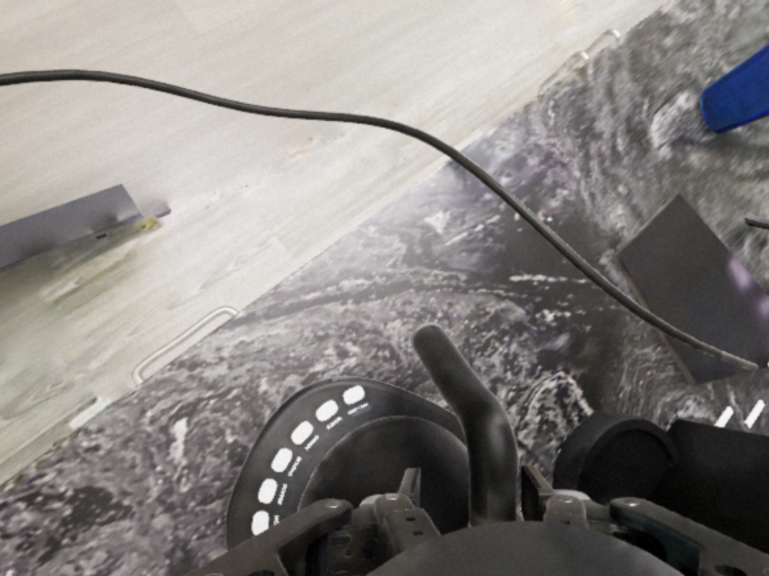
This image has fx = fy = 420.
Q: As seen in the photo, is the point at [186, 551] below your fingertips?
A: Yes.
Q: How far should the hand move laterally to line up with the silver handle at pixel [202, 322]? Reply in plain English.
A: About 246 mm to the left, I think.
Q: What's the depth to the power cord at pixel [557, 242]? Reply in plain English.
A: 341 mm.
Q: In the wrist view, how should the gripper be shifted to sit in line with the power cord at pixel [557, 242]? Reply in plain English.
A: About 80 mm to the right and 150 mm up.
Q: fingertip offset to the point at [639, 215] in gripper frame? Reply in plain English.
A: Approximately 200 mm to the right, 210 mm up and 255 mm forward.
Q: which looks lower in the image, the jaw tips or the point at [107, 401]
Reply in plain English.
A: In the image, the jaw tips appear lower than the point at [107, 401].
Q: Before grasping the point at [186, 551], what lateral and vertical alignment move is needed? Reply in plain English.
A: 185 mm to the left and 72 mm down in the end effector's frame.
